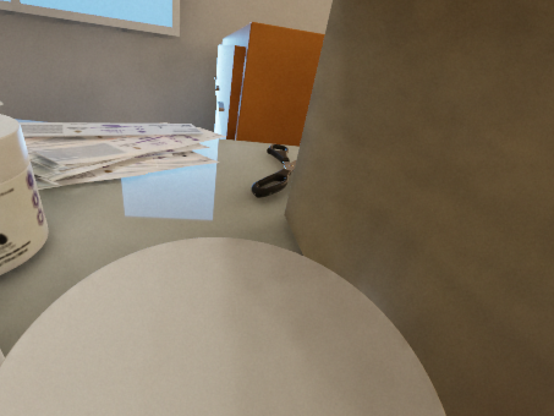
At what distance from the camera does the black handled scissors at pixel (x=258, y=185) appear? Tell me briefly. Somewhere near 354 mm.
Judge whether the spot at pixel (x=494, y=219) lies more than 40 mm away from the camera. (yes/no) Yes.
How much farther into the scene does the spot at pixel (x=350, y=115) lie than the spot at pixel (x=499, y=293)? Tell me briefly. Close to 94 mm.
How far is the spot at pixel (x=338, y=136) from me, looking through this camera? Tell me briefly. I'd estimate 206 mm.
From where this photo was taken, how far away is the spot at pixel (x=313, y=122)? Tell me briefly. 249 mm from the camera.
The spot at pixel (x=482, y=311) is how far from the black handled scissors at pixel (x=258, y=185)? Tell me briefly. Roughly 277 mm.
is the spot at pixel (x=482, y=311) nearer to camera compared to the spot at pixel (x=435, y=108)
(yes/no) Yes.
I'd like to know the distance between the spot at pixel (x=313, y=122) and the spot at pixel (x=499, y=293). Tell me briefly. I'd say 186 mm.
